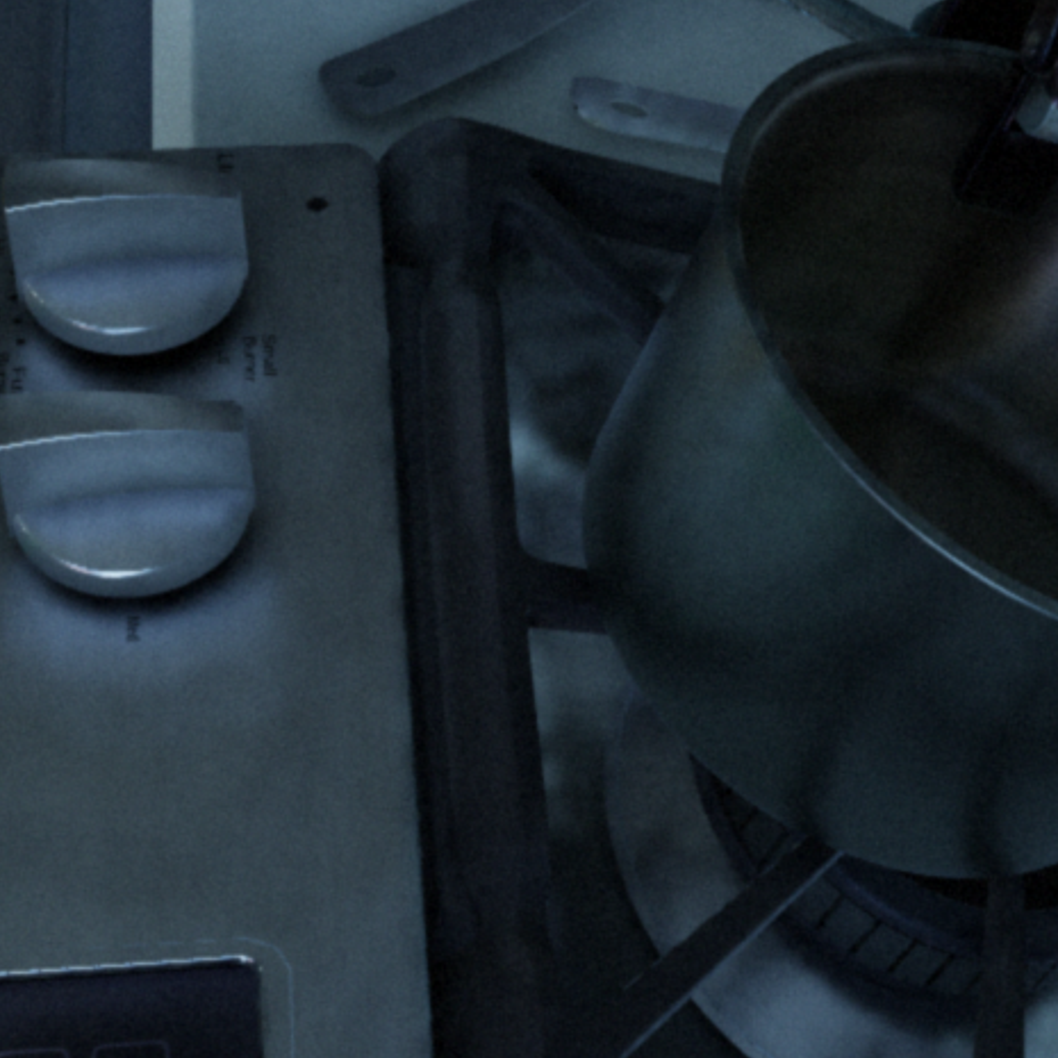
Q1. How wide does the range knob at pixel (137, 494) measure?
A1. 5.3 cm

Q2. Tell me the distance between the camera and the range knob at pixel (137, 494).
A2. 64.4 cm

